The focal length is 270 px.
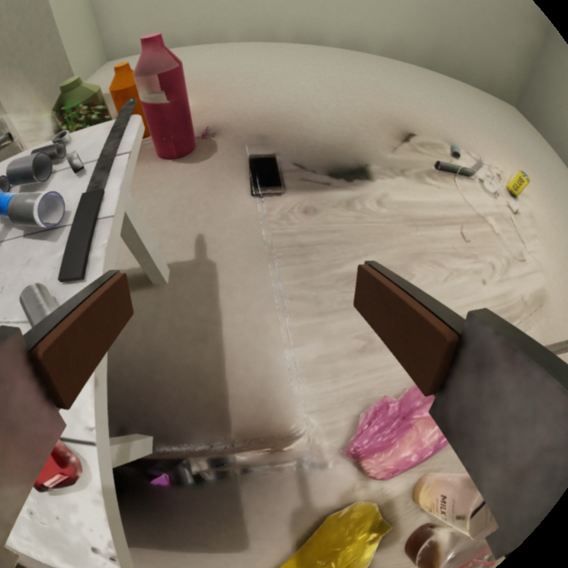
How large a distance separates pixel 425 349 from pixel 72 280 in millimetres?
222

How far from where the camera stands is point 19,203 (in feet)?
0.495

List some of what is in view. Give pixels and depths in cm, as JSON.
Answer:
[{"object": "black saw blade", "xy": [88, 215], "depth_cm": 18.5}, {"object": "pink bottle", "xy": [166, 98], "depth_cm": 47.1}, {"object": "yellow plastic bag", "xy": [351, 527], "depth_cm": 30.0}, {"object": "blue tap", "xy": [4, 203], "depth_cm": 15.7}]

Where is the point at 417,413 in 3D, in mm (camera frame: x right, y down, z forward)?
(235, 222, 397)

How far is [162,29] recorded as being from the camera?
1014 millimetres

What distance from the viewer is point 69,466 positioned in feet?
0.325

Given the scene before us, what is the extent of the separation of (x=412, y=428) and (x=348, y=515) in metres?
0.176

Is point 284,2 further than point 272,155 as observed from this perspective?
Yes

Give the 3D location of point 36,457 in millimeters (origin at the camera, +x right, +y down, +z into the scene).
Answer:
(-43, 34, 27)

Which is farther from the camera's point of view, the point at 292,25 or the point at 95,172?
the point at 292,25

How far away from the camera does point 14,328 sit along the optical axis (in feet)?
0.098

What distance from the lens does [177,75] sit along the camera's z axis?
443 millimetres

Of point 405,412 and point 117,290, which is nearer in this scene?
point 117,290

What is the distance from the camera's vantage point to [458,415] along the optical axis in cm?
4.2

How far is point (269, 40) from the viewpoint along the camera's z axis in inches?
47.89

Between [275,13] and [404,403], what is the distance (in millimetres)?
1923

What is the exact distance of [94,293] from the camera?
59mm

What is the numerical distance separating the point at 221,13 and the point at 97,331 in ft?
6.197
